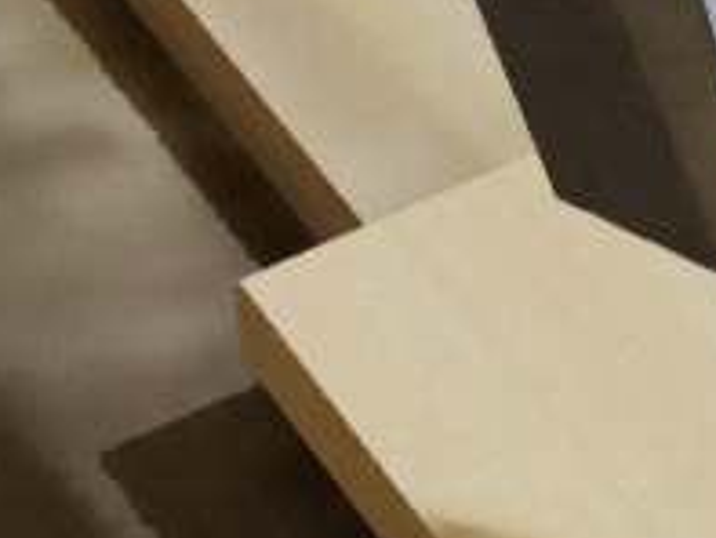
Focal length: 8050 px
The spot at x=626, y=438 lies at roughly 0.63 m from the camera.
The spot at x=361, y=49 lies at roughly 0.67 m from the camera.
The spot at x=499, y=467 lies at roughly 0.62 m from the camera.
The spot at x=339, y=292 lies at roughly 0.64 m from the camera.
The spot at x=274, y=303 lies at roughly 0.64 m from the camera.
